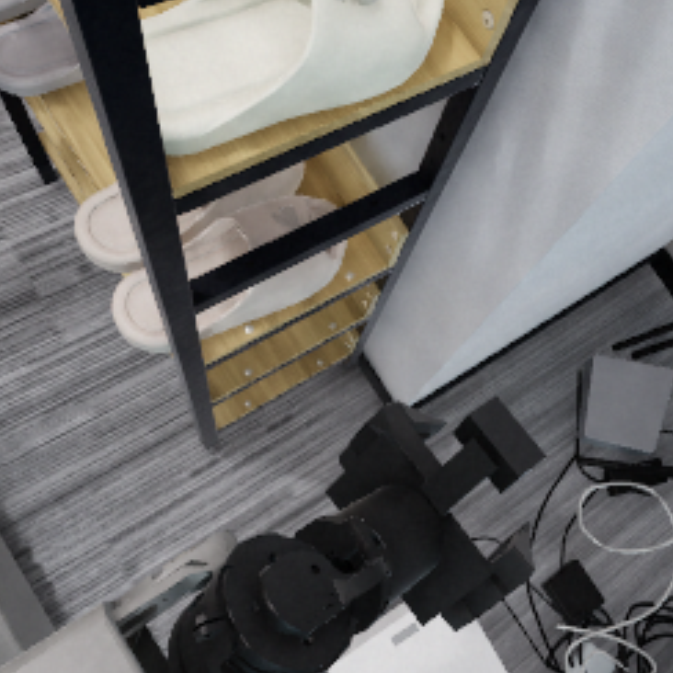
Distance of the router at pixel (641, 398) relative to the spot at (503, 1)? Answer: 1.0 m
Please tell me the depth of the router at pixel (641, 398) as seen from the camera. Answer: 1.3 m
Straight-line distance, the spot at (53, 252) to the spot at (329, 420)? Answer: 0.6 m
